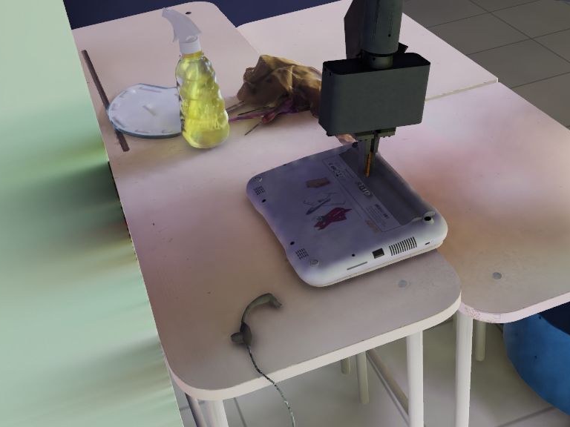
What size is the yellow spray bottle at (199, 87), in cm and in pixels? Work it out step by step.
Physical span ≈ 15.8 cm
Edge pixels: (195, 52), (207, 148)
Apparent span = √((207 − 195)² + (148 − 52)²) = 97 px
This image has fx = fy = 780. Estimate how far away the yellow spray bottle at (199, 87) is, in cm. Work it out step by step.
Depth = focal length × physical span ÷ apparent span = 780 × 15.8 ÷ 97 = 127.1 cm
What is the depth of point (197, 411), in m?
1.507
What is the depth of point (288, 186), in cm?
112.4
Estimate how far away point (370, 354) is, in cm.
158.4
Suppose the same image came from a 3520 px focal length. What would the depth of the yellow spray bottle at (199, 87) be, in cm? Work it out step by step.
Depth = focal length × physical span ÷ apparent span = 3520 × 15.8 ÷ 97 = 573.4 cm
